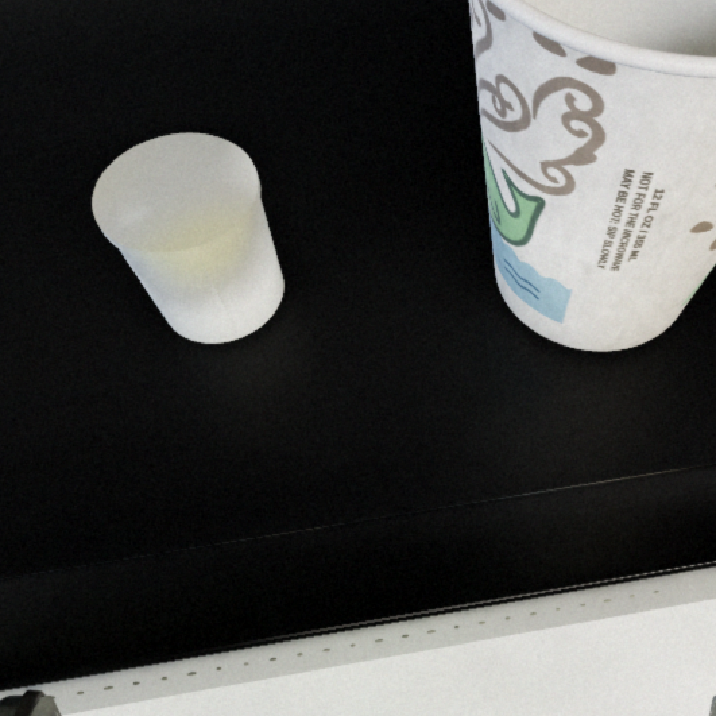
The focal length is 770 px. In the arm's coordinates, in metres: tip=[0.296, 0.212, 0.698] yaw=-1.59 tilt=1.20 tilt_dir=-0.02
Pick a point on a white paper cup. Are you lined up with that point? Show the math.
White paper cup: pixel (680, 51)
Going straight down, the gripper lands: below the image
Offset right in the image ≈ 0.072 m
Offset up in the image ≈ 0.146 m
Image right, in the arm's axes = (cos(yaw), sin(yaw)) = (cos(-1.59), sin(-1.59)) = (-0.019, -1.000)
Image up, in the arm's axes = (-sin(yaw), cos(yaw)) = (1.000, -0.019)
Move = offset right × image right + offset up × image up = 0.072 × (-0.019, -1.000) + 0.146 × (1.000, -0.019) = (0.145, -0.075) m
Target = tip + move = (0.296, 0.212) + (0.145, -0.075) = (0.441, 0.137) m
Distance to move = √(0.145² + (-0.075)²) = 0.163 m
Lined up (within 0.02 m)? 0.163 ≥ 0.02, so no
